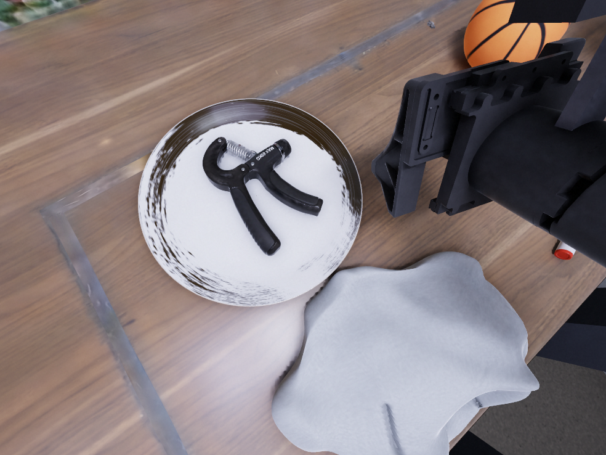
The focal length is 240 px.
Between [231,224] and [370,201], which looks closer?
[231,224]

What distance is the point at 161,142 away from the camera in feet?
0.94

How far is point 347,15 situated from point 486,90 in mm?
384

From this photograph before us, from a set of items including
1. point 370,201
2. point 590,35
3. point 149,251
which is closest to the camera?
point 149,251

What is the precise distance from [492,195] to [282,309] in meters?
0.21

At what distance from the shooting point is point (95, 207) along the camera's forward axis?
27.5cm

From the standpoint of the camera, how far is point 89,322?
24.1 centimetres

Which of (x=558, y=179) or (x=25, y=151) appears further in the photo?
(x=25, y=151)

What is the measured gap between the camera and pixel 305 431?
194 mm

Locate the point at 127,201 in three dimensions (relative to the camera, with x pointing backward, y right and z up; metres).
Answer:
(-0.280, -0.208, 0.030)

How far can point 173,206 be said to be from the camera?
28.0cm

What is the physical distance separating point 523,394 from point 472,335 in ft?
0.24

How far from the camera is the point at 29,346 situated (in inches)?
9.05

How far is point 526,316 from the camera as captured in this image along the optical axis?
0.29 meters

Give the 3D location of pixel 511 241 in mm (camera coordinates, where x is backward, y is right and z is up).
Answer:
(-318, 274, -20)

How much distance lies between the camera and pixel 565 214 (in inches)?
4.62

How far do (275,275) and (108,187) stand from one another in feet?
0.74
